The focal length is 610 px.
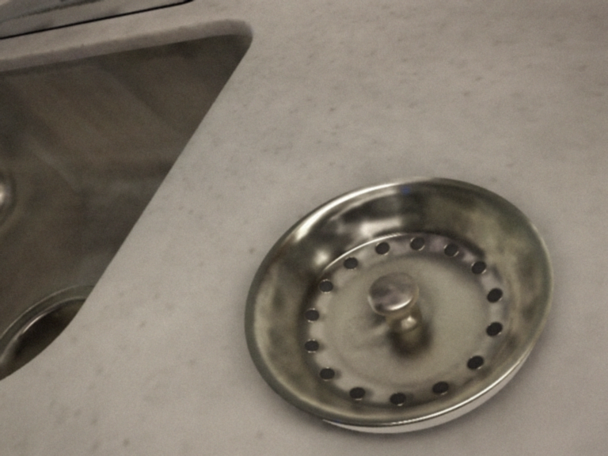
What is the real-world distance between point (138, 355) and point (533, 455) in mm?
128

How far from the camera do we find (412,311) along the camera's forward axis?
6.70 inches

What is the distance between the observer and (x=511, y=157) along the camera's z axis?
0.703ft

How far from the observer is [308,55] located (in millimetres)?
316

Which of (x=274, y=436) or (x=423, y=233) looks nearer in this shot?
(x=274, y=436)

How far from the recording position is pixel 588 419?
0.14 m

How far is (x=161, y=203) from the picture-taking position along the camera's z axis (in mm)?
266

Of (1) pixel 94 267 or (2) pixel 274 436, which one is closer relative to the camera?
(2) pixel 274 436

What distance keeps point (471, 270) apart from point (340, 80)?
143 mm

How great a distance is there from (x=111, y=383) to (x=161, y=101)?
31.2 cm

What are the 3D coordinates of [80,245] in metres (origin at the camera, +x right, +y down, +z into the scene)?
(-0.196, 0.015, 0.534)

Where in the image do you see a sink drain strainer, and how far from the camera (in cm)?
(336, 321), 18.0 cm

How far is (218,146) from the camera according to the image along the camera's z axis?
0.928ft

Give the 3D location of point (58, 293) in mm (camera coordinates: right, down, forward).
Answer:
(-201, 53, 498)

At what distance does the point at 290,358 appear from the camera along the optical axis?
16.8 centimetres

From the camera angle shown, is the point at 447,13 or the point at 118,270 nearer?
the point at 118,270

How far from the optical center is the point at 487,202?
0.17 meters

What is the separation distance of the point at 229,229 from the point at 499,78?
0.12 m
